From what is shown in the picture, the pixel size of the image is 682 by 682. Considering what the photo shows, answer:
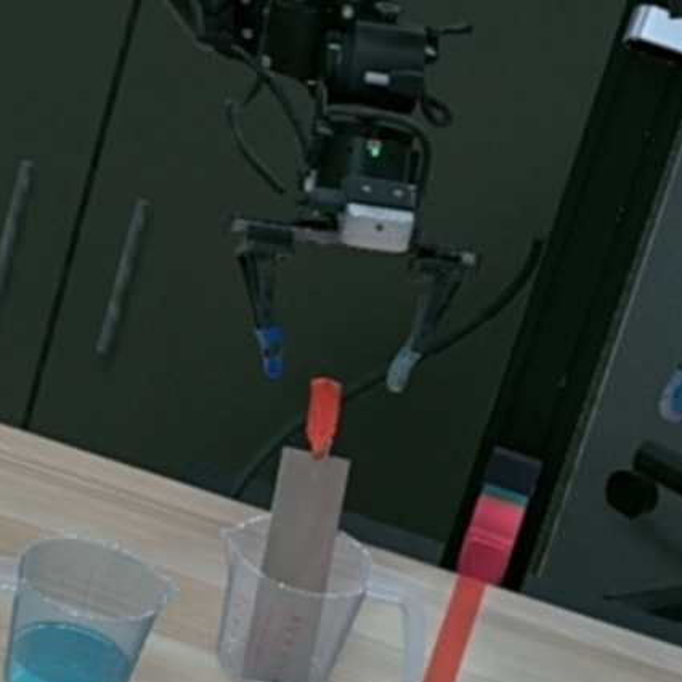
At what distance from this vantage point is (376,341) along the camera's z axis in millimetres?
3538

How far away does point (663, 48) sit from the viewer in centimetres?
277.0

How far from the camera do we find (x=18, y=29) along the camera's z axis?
3.488 m

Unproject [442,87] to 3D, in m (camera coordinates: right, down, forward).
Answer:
(0.081, -0.202, 3.435)

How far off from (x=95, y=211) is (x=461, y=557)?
0.722 m

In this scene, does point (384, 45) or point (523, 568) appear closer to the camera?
point (384, 45)

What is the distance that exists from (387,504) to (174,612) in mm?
827

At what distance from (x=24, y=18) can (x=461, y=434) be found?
1.627 feet

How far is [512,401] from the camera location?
9.647 ft

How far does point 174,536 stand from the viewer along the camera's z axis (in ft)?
9.413

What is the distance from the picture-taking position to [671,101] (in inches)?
111.02

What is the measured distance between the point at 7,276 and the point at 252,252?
92.9 centimetres

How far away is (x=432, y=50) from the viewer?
2.708 m

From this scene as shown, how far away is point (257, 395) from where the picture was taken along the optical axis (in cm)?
358.0

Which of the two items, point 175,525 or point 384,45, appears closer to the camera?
point 384,45

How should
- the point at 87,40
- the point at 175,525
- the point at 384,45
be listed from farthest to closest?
the point at 87,40 > the point at 175,525 > the point at 384,45

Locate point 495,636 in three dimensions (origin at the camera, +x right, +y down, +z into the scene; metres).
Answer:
(0.103, 0.197, 2.865)

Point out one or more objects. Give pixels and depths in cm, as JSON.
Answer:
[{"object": "clear measuring cup", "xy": [89, 617], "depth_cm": 258.0}, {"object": "metal strip", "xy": [318, 504], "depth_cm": 274.9}]
